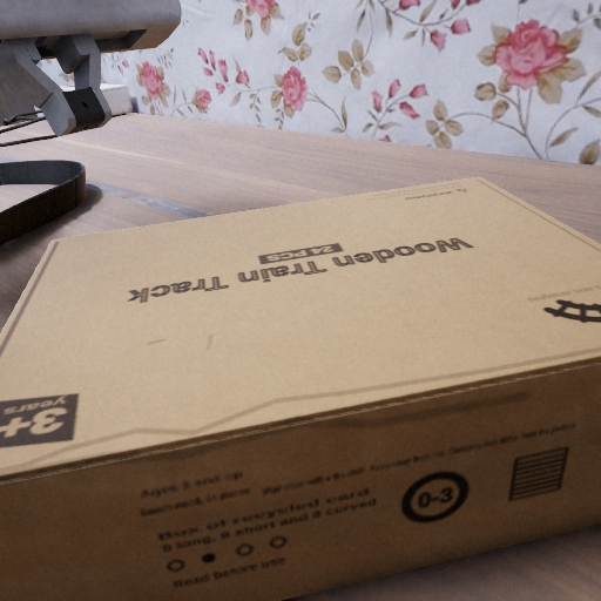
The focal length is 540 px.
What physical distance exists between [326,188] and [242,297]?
327mm

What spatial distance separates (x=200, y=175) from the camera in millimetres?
559

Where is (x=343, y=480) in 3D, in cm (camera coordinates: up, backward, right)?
(-4.6, -13.8, 1.1)

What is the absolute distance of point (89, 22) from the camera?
298 millimetres

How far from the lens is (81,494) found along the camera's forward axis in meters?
0.124

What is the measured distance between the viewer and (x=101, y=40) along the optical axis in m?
0.336

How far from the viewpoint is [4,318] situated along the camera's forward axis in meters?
0.323

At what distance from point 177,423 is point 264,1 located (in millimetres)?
658

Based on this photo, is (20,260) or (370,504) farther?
(20,260)

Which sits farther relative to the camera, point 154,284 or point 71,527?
point 154,284

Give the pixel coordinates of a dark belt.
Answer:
(45, 202)

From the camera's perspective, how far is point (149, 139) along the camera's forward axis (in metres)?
0.739

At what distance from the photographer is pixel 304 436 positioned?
0.128 meters

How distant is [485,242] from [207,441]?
0.129m

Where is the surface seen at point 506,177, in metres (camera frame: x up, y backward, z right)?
(0.106, -0.470, 0.178)

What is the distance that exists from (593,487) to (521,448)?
34mm

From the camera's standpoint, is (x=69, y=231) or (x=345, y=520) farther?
(x=69, y=231)

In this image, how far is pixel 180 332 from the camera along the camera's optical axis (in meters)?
0.162
